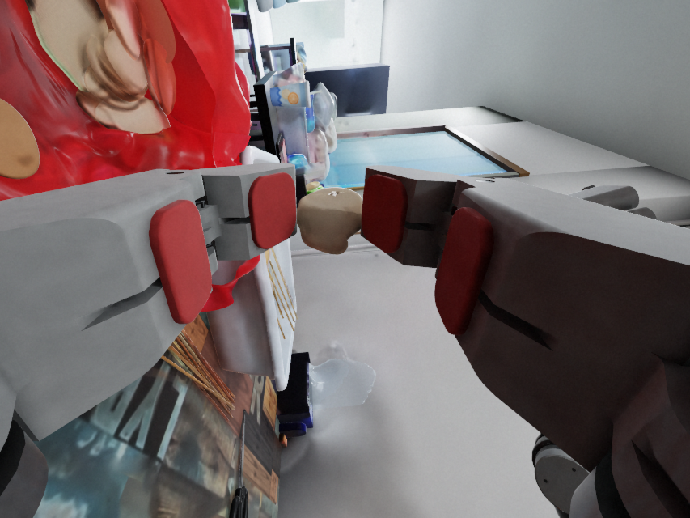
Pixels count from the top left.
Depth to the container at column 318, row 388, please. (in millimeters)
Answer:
729mm
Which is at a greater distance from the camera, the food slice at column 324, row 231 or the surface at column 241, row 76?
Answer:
The surface at column 241, row 76
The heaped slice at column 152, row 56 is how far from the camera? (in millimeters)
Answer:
190mm
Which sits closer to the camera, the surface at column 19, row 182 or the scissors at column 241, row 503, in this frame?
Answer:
The surface at column 19, row 182
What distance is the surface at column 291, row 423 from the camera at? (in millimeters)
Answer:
708mm
